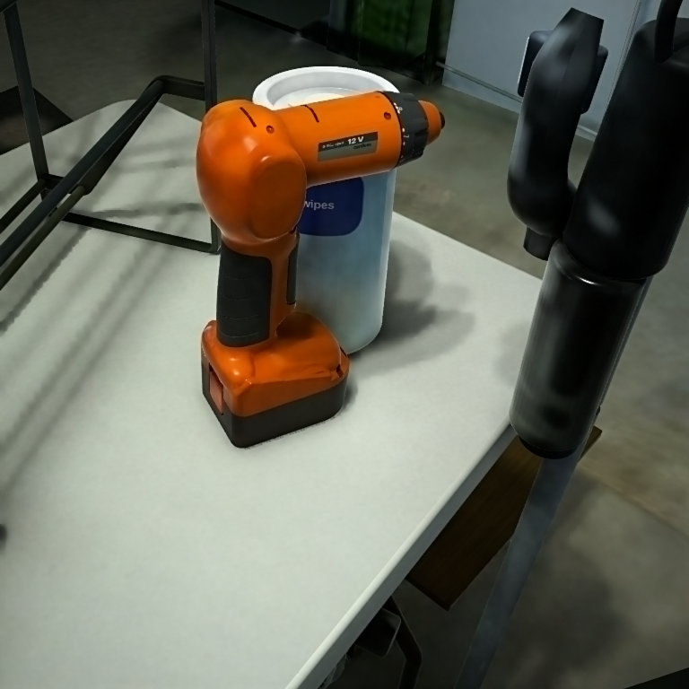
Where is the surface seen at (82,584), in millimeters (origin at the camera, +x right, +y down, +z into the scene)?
(-169, 155, 549)

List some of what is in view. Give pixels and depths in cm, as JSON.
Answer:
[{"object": "black wire rack", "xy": [105, 156], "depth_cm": 76.1}]

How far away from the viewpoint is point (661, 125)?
1.502 feet

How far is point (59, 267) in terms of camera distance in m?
0.778

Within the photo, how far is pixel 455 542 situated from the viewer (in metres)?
1.240

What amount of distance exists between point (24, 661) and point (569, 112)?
17.76 inches

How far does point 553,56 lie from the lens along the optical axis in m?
0.459

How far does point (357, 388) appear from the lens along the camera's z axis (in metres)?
0.694

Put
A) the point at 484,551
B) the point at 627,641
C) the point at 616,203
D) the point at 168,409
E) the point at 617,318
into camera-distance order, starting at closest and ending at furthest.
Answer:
the point at 616,203 → the point at 617,318 → the point at 168,409 → the point at 484,551 → the point at 627,641

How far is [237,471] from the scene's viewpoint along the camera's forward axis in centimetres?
62.4

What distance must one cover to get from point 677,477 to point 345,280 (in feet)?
4.357

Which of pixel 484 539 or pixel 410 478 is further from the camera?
pixel 484 539

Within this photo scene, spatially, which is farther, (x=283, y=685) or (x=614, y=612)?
(x=614, y=612)

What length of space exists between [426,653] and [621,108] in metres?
1.167

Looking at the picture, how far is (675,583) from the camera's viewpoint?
1568 mm

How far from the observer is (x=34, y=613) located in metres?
0.532

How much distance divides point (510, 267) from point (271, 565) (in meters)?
0.399

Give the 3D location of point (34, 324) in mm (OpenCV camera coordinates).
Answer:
(-263, -17, 721)
